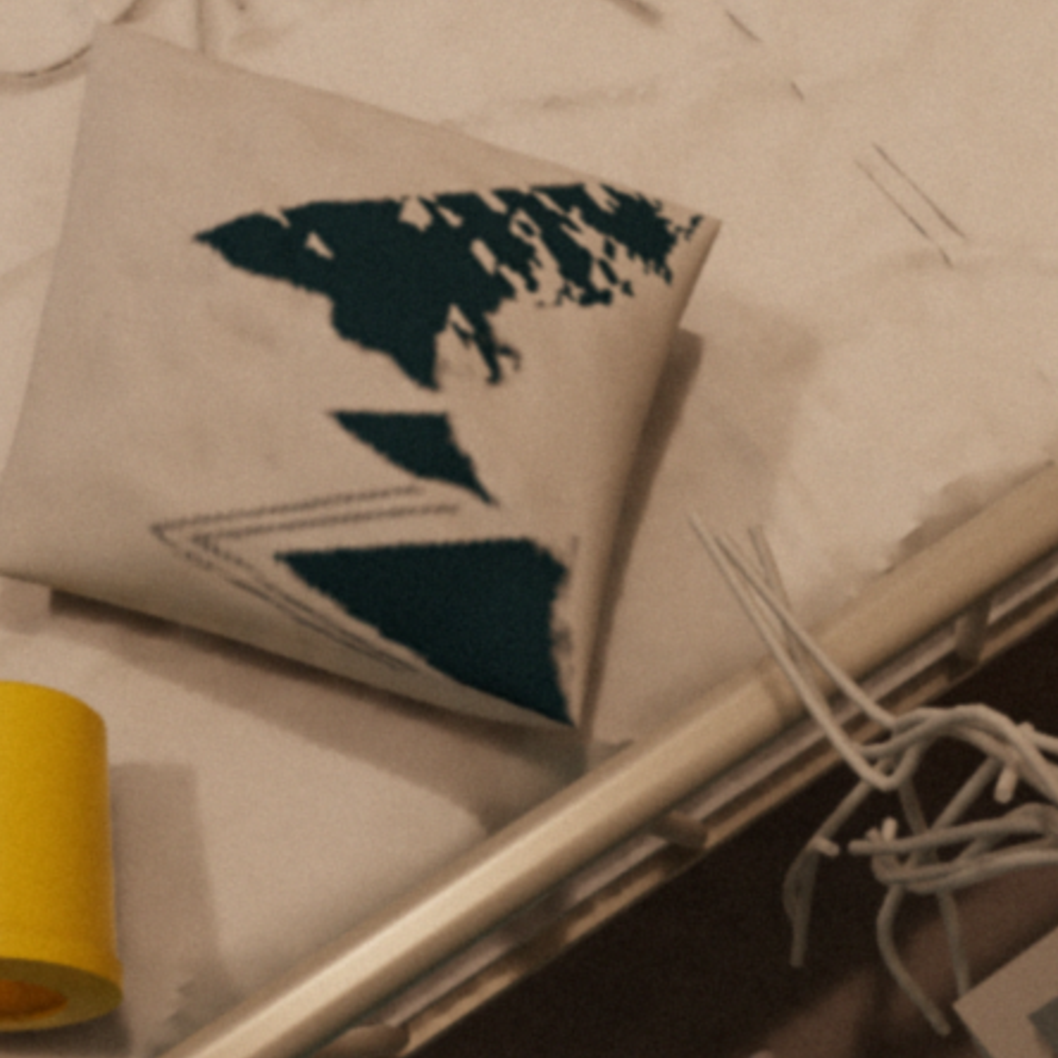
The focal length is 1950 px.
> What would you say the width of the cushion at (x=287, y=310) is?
32.6 cm, roughly.
